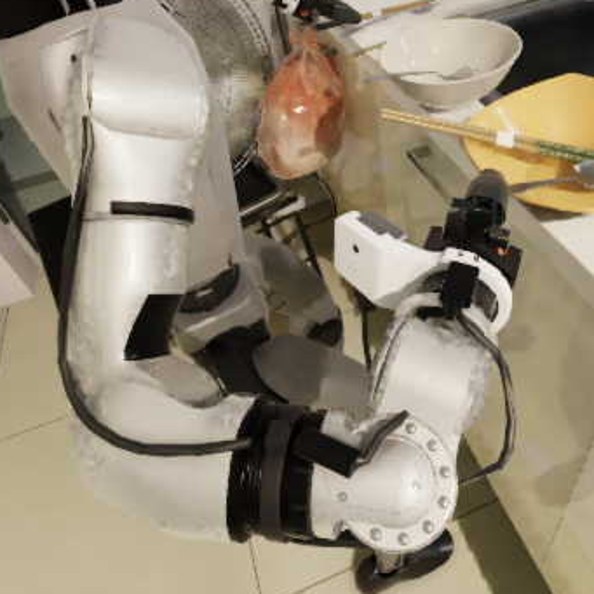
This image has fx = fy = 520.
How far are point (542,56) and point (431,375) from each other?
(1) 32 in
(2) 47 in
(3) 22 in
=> 1
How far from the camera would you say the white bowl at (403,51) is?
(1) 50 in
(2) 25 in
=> 2
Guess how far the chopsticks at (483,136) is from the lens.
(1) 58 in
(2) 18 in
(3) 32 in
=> 2
